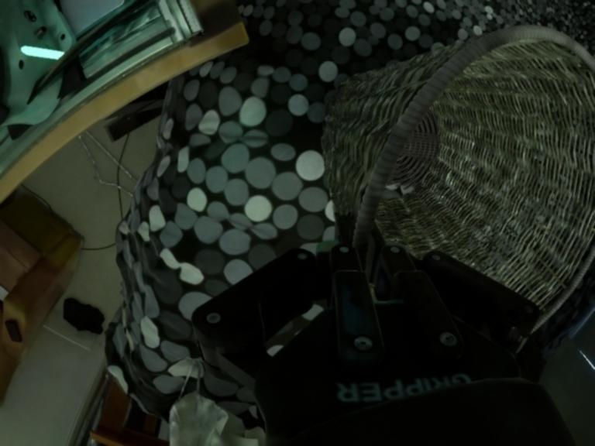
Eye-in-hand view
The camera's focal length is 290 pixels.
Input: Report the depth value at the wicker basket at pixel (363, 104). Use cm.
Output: 18.6 cm
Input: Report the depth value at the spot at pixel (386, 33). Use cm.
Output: 33.9 cm
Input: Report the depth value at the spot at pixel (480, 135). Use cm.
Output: 31.4 cm
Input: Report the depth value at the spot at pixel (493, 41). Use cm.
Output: 9.1 cm
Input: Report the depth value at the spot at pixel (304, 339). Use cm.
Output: 8.1 cm
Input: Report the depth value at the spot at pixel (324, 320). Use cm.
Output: 8.8 cm
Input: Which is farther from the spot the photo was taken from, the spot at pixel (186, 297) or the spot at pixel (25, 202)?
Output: the spot at pixel (25, 202)
